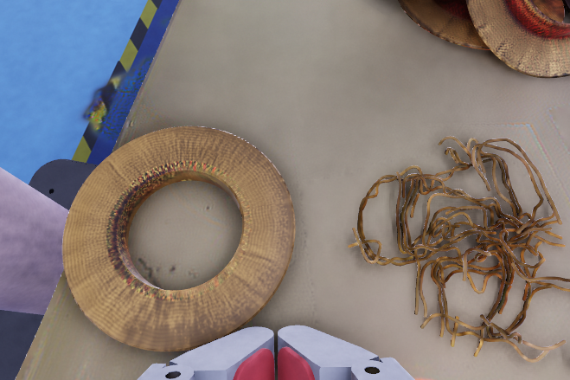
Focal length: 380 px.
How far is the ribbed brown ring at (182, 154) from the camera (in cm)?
21.2
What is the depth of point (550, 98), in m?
0.271
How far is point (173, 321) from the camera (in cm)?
19.9
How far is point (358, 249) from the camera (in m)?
0.230
